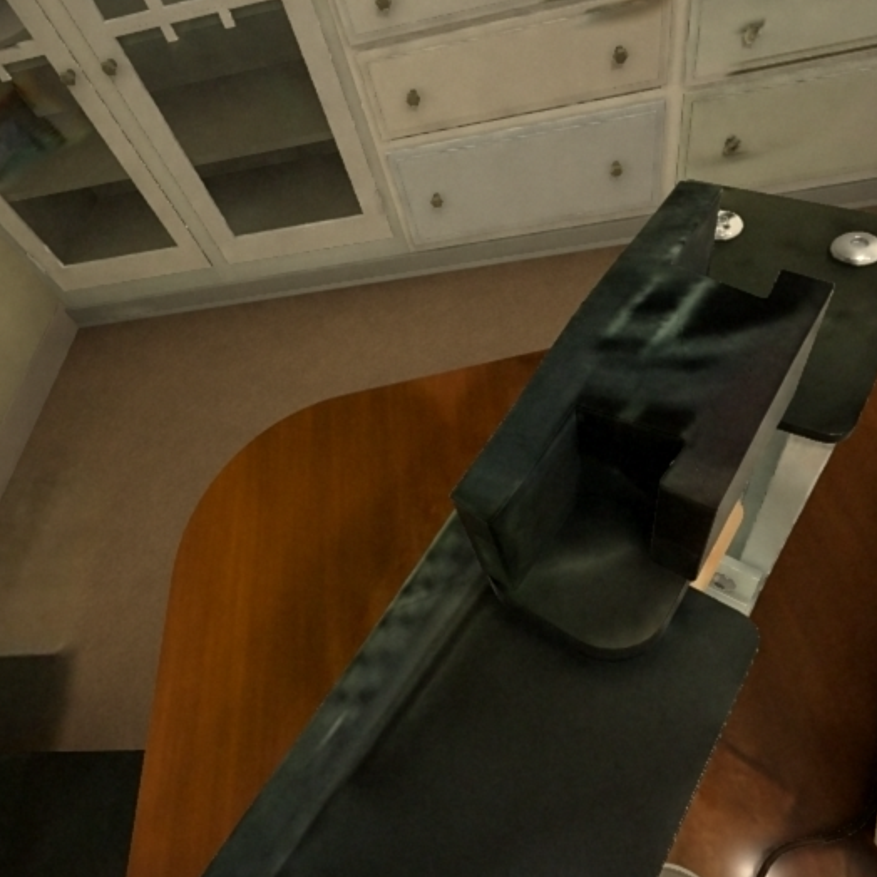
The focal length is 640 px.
object length the drawer near (536, 194) (meters)	0.6
the drawer near (536, 194) distance from lens (meters)	1.6
